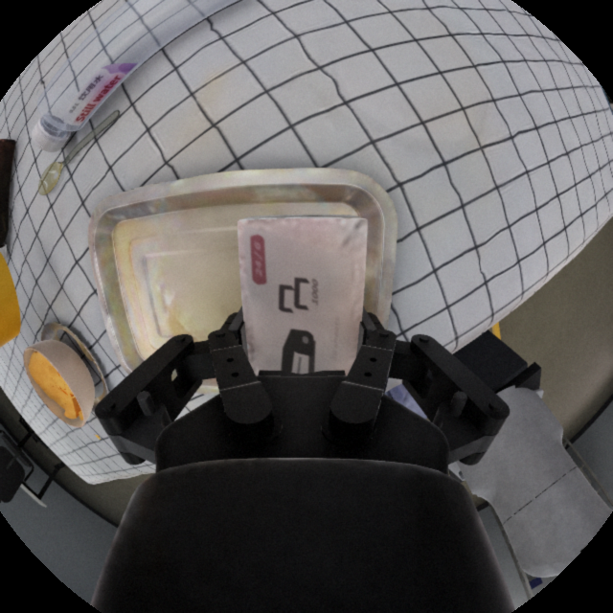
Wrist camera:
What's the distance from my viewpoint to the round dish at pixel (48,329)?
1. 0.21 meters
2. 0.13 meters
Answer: 1.
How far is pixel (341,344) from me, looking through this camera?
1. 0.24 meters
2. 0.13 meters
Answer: 2.
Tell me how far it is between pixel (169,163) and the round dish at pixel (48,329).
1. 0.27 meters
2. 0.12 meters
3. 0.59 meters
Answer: 1.
